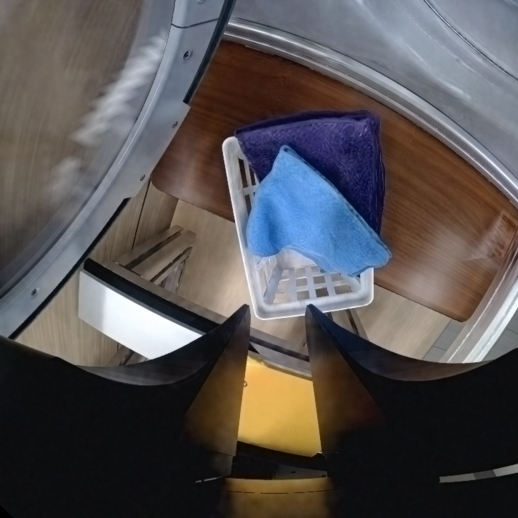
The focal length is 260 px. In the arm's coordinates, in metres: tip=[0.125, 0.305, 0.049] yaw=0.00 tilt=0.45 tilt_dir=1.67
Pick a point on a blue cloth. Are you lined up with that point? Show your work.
Blue cloth: pixel (281, 219)
Going straight down, the gripper lands at: (281, 249)
Gap right in the picture ≈ 0.000 m
Gap up in the picture ≈ 0.029 m
Picture right, in the arm's axes = (cos(yaw), sin(yaw)) = (cos(0.00), sin(0.00)) = (1.000, 0.000)
Picture up, in the arm's axes = (-sin(yaw), cos(yaw)) = (0.000, 1.000)
Move = gap right * picture right + gap up * picture up = 0.000 * (1.000, 0.000) + 0.029 * (0.000, 1.000) = (0.000, 0.029) m
New position = tip + move = (0.125, 0.305) + (0.000, 0.029) = (0.125, 0.334) m
Distance to move = sqrt(0.000^2 + 0.029^2) = 0.029 m
Lined up (within 0.02 m)? 0.029 >= 0.02, so no
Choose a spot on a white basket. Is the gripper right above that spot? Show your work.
White basket: pixel (235, 181)
Going straight down, the gripper lands at: (281, 249)
Gap right in the picture ≈ -0.035 m
Gap up in the picture ≈ 0.058 m
Picture right, in the arm's axes = (cos(yaw), sin(yaw)) = (cos(0.00), sin(0.00)) = (1.000, 0.000)
Picture up, in the arm's axes = (-sin(yaw), cos(yaw)) = (0.000, 1.000)
Move = gap right * picture right + gap up * picture up = -0.035 * (1.000, 0.000) + 0.058 * (0.000, 1.000) = (-0.035, 0.058) m
New position = tip + move = (0.125, 0.305) + (-0.035, 0.058) = (0.090, 0.363) m
Distance to move = sqrt((-0.035)^2 + 0.058^2) = 0.068 m
Lined up (within 0.02 m)? 0.068 >= 0.02, so no
